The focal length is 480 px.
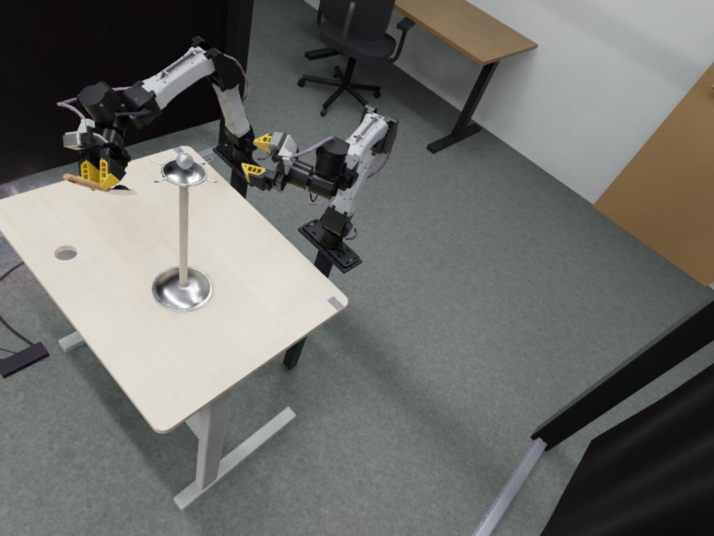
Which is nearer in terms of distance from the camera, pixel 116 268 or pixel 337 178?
pixel 337 178

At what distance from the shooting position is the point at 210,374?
1.12 metres

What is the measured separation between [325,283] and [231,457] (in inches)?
30.47

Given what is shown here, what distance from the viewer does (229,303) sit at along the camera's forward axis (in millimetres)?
1259

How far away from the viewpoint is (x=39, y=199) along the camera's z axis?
1310 mm

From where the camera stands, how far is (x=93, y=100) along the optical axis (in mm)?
1050

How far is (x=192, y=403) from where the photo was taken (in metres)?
1.06

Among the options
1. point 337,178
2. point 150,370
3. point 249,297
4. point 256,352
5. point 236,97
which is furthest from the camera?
point 236,97

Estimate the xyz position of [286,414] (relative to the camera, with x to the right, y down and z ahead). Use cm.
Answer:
(-27.1, 56.2, 184.8)

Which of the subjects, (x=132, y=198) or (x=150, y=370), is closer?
(x=150, y=370)

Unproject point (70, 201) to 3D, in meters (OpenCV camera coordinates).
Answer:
(-0.794, -0.184, 1.335)

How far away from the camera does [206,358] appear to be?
114.2cm

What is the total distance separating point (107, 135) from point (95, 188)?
13.3 cm

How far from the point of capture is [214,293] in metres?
1.27

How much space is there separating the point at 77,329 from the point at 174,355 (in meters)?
0.22

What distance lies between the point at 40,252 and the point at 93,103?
1.370 feet

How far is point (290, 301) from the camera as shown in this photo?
1.32 metres
